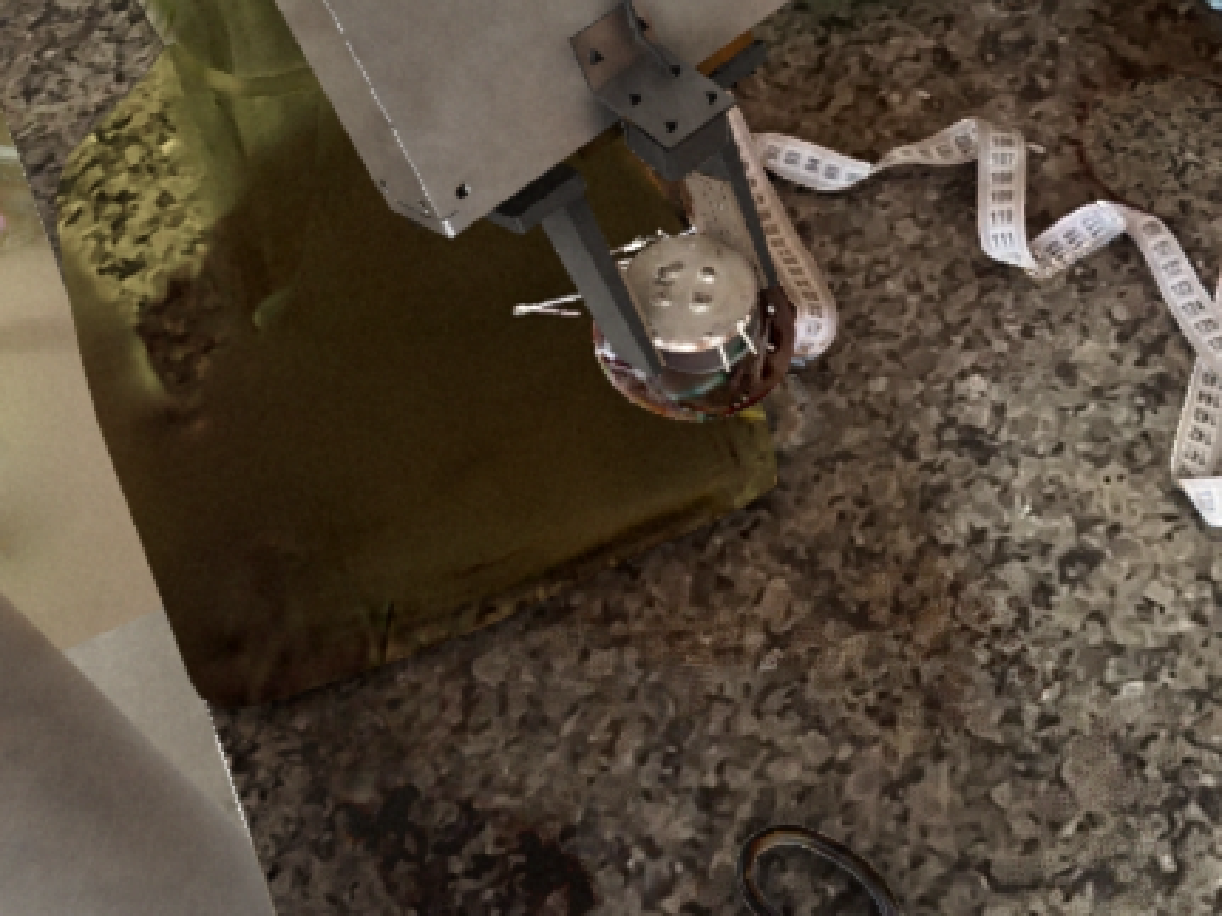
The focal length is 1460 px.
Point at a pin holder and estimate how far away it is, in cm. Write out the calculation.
Pixel: (715, 367)
Edges: (671, 416), (720, 241)
Apparent span = sqrt((720 - 671)^2 + (416 - 241)^2) = 182 px
Physical span ≈ 6.4 cm
Distance from the camera = focal length * physical span / apparent span = 1460 * 6.4 / 182 = 51.3 cm
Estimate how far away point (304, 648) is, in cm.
53.6
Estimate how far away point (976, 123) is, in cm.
62.6
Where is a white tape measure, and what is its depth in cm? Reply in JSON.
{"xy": [1200, 463], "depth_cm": 55.4}
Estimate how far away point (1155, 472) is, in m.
0.56
